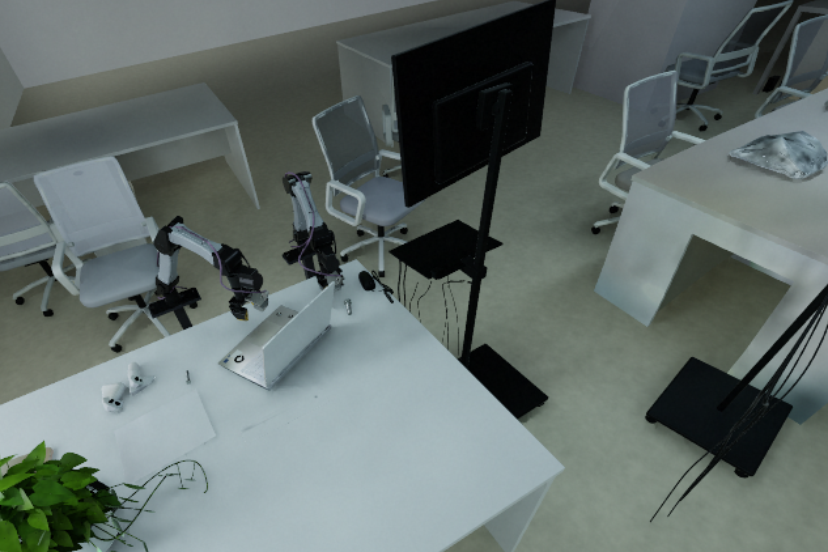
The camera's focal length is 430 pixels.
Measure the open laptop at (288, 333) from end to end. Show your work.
Real span ≈ 44.2 cm
Opposite edges: (242, 377), (333, 292)
Apparent span = √((333 − 242)² + (377 − 292)²) = 125 px
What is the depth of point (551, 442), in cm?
207.9
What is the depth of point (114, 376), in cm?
160.7
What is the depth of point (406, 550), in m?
1.105
